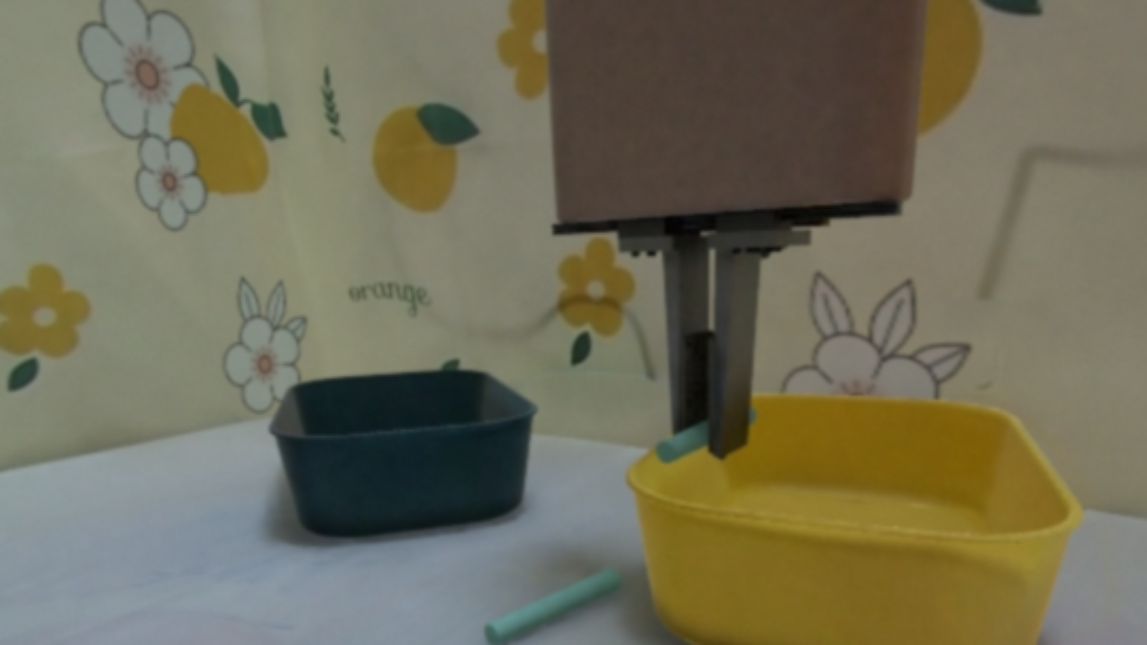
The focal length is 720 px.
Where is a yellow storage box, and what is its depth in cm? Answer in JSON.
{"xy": [889, 502], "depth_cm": 44.2}
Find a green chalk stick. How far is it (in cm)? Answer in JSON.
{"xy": [604, 580], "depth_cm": 33.2}
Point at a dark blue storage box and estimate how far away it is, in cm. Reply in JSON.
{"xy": [339, 478], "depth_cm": 40.2}
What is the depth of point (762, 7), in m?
0.245
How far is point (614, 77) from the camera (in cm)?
28.7
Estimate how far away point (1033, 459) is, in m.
0.313
